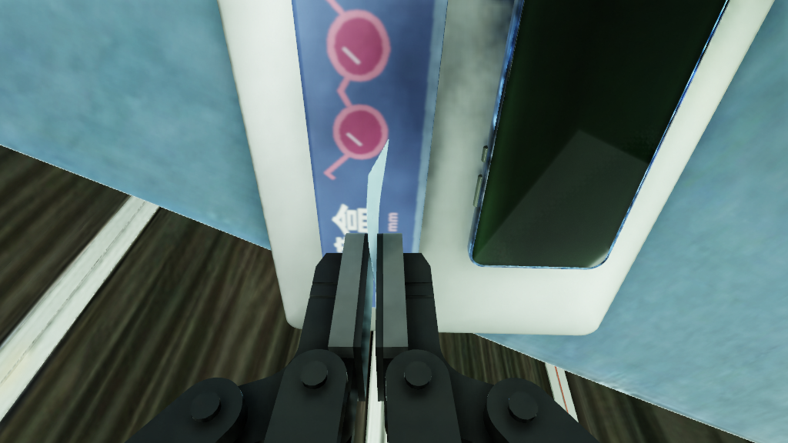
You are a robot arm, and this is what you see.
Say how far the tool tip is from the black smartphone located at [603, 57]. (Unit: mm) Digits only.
124
